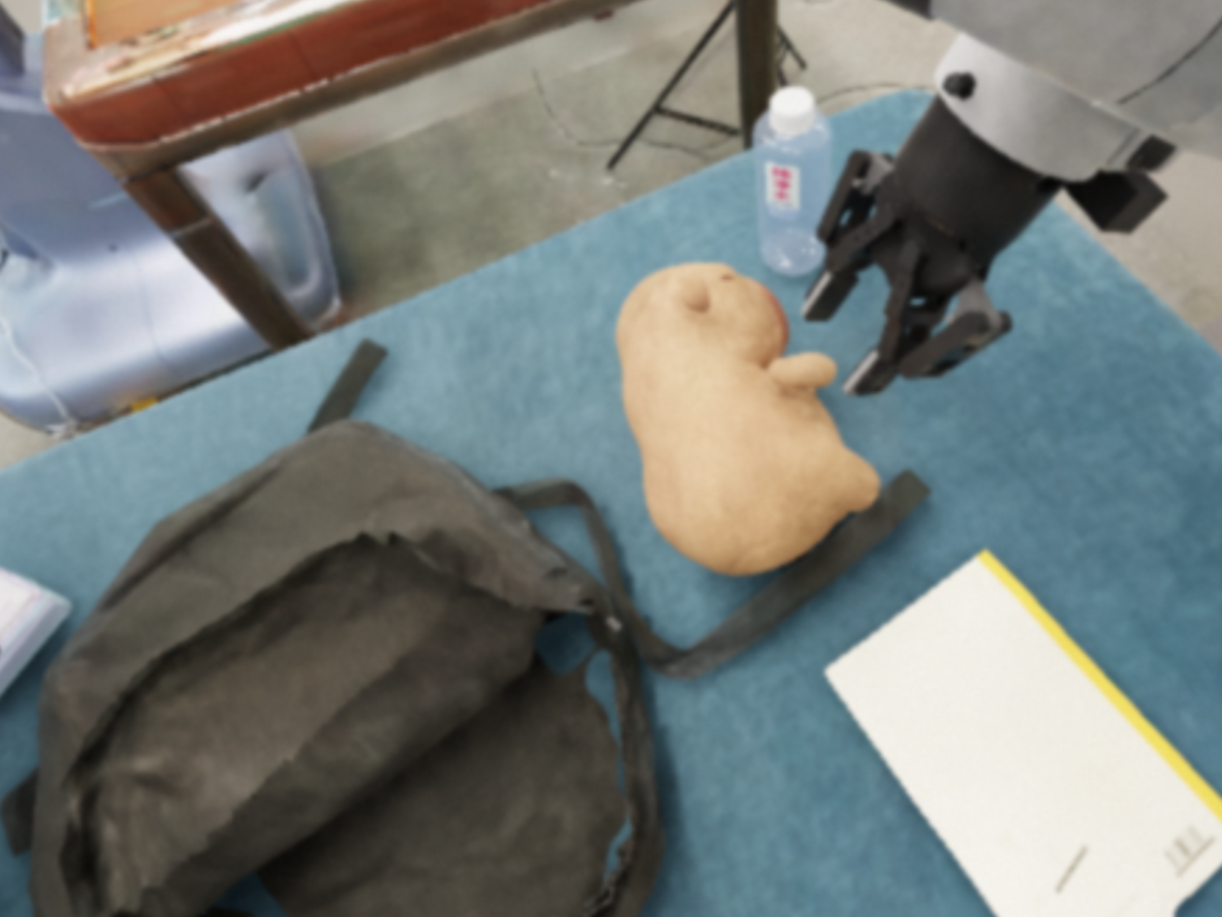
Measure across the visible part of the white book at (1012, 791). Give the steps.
Physical span ≈ 14.4 cm
Edge pixels: (945, 842), (1129, 704)
Span in pixels = sqrt((1129 - 945)^2 + (842 - 704)^2) = 230 px
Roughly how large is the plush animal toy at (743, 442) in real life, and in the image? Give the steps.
Physical span ≈ 20.2 cm
Edge pixels: (675, 265), (789, 561)
Span in pixels = sqrt((789 - 675)^2 + (561 - 265)^2) = 317 px
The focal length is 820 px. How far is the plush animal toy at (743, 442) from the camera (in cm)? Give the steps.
Depth = focal length * physical span / span in pixels = 820 * 20.2 / 317 = 52.3 cm
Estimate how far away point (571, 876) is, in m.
0.486
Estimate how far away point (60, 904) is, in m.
0.482
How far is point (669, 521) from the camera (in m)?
0.505
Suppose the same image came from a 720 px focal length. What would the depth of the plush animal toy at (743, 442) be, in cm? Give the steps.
Depth = focal length * physical span / span in pixels = 720 * 20.2 / 317 = 45.9 cm
